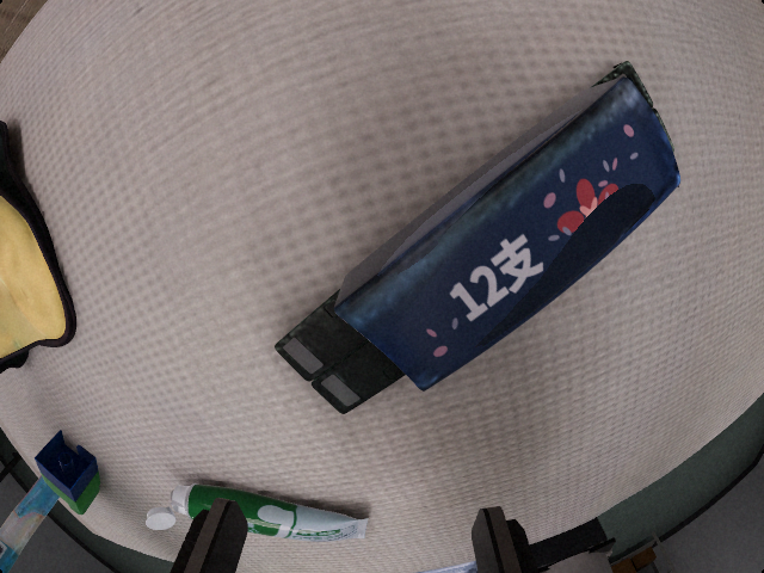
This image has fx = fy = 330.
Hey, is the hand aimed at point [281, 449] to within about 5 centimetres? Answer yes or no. No.
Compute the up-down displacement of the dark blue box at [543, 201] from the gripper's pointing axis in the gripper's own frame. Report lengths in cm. 10.4 centimetres up.
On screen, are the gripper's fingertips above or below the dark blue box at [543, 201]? Below.
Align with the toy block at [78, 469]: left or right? Left.
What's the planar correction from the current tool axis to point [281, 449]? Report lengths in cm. 7.0 centimetres left / 8.4 centimetres down.
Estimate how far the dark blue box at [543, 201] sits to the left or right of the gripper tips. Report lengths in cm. 6.9 centimetres right.
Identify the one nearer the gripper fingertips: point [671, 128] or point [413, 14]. Point [413, 14].
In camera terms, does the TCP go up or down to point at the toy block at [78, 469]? Down.
